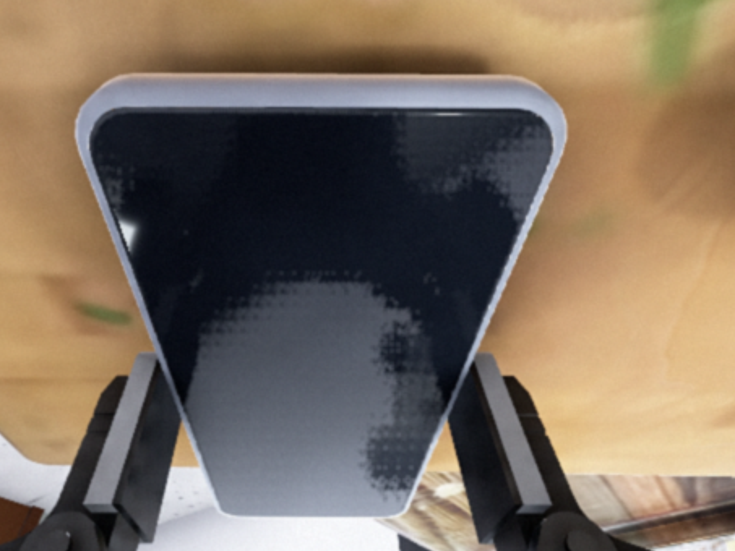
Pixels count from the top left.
In this image, the depth of the spot at pixel (80, 535) is roughly 6 cm.
Comparing how far the phone at (270, 222) and the spot at pixel (325, 448) are from the camera, the farther is the spot at pixel (325, 448).
Between the spot at pixel (641, 376) and the spot at pixel (370, 376), the one that comes first in depth is the spot at pixel (370, 376).
